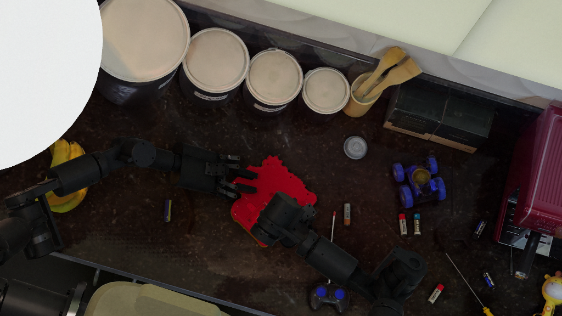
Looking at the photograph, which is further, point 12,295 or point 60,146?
point 60,146

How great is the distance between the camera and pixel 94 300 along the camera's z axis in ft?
12.087

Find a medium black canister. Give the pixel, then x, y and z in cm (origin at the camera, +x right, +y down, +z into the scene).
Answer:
(225,66), at (-12.4, -20.3, 436.0)

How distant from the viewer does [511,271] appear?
176.17 inches

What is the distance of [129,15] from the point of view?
426.9 cm

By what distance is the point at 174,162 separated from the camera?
426.5 centimetres

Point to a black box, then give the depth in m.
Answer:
(414, 119), 4.426 m

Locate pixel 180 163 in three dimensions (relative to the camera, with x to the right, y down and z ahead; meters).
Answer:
(-0.218, 0.011, 4.272)

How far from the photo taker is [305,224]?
4.239 metres

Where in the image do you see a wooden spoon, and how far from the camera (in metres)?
(388, 57), 4.289 metres

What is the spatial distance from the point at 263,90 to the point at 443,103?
407 mm

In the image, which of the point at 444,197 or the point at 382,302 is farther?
the point at 444,197

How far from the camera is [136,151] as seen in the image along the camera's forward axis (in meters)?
4.121

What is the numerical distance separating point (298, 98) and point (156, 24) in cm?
42.0

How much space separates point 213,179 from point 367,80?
41.2cm

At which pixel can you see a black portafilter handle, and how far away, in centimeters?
(534,240), 430.7 centimeters

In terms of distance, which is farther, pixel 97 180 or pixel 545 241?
pixel 545 241

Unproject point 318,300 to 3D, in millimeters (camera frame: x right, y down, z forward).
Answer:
(84, 318, 4380)

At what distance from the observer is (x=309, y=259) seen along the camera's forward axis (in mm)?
3999

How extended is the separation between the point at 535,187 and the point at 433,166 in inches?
13.14

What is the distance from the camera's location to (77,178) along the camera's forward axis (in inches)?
160.37
